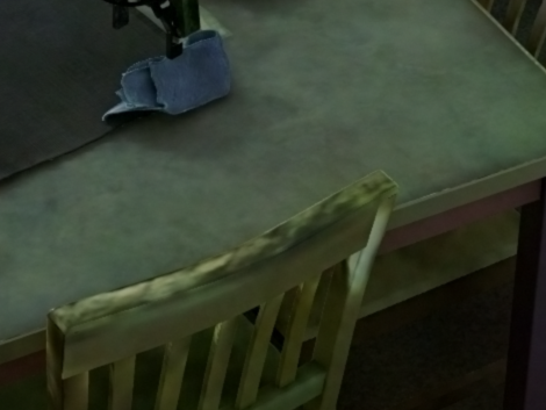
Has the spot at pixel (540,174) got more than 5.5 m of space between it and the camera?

no

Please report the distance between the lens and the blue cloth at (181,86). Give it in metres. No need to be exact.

2.8 m

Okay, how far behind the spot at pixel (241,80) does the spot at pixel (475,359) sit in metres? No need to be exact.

0.7 m

